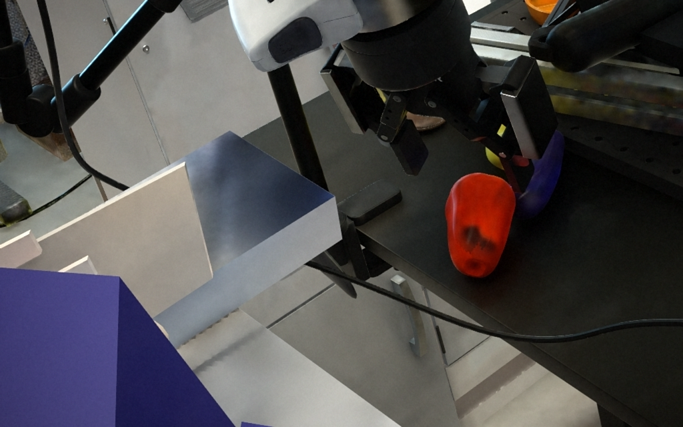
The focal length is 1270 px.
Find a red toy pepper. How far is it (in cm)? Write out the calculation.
Location: (472, 227)
Edges: (446, 217), (508, 232)
Apparent size = sqrt((508 - 446)^2 + (232 - 217)^2) = 64 px
True size ≈ 4.4 cm
Distance = focal length * true size / apparent size = 1270 * 4.4 / 64 = 87.3 cm
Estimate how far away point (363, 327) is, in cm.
156.2
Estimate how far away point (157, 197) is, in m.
0.59
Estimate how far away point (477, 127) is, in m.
0.77
